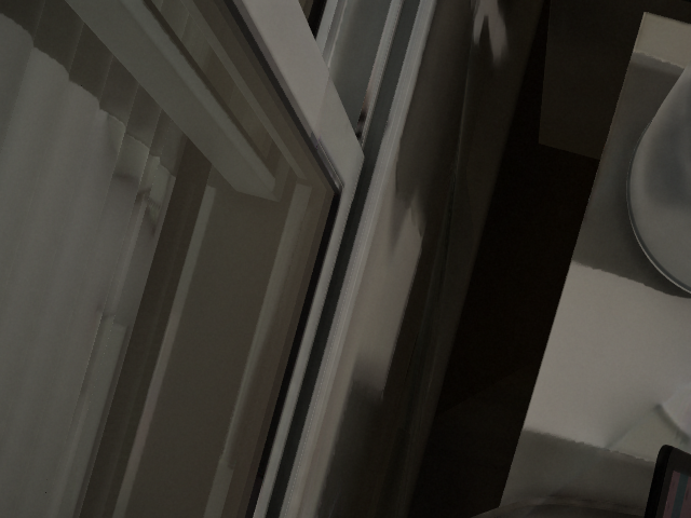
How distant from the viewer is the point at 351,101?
0.75 meters

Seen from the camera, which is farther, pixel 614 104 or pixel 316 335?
pixel 614 104

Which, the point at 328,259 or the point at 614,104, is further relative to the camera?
the point at 614,104

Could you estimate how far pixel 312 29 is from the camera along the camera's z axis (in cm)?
71.5

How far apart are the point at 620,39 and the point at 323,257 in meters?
0.61

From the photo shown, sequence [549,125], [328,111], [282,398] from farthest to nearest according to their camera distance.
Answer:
[549,125] → [282,398] → [328,111]

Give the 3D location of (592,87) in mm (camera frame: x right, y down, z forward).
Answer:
(199, -138, 1412)

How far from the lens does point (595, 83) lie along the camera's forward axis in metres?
1.40

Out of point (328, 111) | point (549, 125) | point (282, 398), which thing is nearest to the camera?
point (328, 111)

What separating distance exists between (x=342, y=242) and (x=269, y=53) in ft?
0.85

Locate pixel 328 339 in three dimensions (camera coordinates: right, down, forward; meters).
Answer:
(-0.007, 0.033, 0.709)

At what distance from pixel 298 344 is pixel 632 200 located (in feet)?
0.83

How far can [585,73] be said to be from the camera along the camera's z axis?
1373 millimetres

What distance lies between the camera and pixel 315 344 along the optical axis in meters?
0.73

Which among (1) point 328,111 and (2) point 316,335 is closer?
(1) point 328,111

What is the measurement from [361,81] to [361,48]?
1.5cm

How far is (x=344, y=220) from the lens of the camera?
2.374 feet

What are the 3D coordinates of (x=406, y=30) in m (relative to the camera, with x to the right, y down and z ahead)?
(0.026, -0.097, 0.745)

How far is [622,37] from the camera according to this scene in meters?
1.24

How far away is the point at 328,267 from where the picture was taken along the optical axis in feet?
2.33

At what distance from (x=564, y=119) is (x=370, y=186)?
863 mm

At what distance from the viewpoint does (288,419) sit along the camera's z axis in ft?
2.33

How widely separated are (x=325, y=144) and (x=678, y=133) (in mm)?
154
